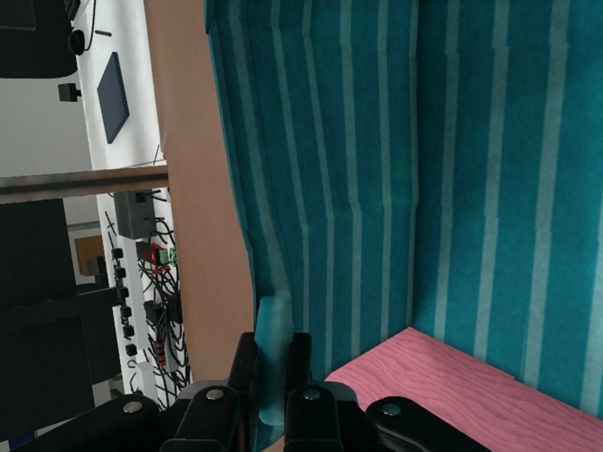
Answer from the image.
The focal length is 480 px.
d(the surface at [372, 74], the surface at [452, 238]) - 9.3 centimeters
which nearer the surface at [137, 232] or the surface at [452, 238] - the surface at [452, 238]
the surface at [372, 74] range from camera - 23.0 centimeters
